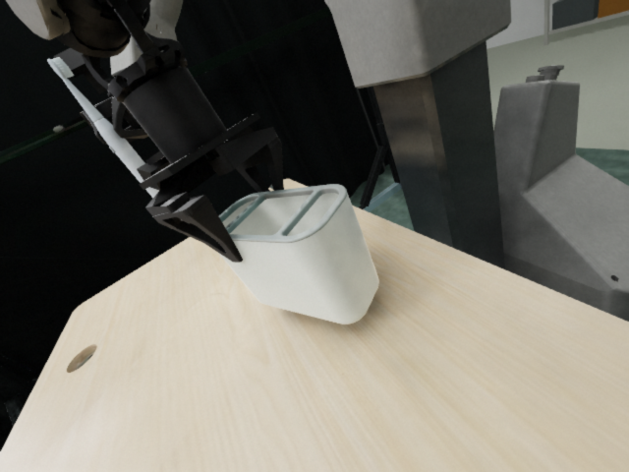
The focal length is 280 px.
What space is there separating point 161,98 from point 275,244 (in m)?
0.135

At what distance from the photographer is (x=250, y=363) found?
315 millimetres

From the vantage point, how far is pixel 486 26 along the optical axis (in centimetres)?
35.3

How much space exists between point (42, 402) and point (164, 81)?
0.509m

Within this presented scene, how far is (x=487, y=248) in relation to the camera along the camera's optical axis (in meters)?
0.554

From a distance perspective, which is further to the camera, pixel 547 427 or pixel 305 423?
pixel 305 423

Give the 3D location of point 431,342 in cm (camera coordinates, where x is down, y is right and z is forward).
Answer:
(9.4, 10.4, 24.9)

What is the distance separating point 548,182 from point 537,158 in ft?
0.215

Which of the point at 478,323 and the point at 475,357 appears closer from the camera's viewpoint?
the point at 475,357

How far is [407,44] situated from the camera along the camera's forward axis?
0.339 metres

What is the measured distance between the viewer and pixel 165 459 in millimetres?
265

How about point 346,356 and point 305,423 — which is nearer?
point 305,423

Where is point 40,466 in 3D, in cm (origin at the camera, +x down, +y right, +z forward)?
(26.2, -31.1, 32.1)

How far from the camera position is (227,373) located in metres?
0.317

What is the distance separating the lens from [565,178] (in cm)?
57.5

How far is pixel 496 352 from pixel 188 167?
30.3cm

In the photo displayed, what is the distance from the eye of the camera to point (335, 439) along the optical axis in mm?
220
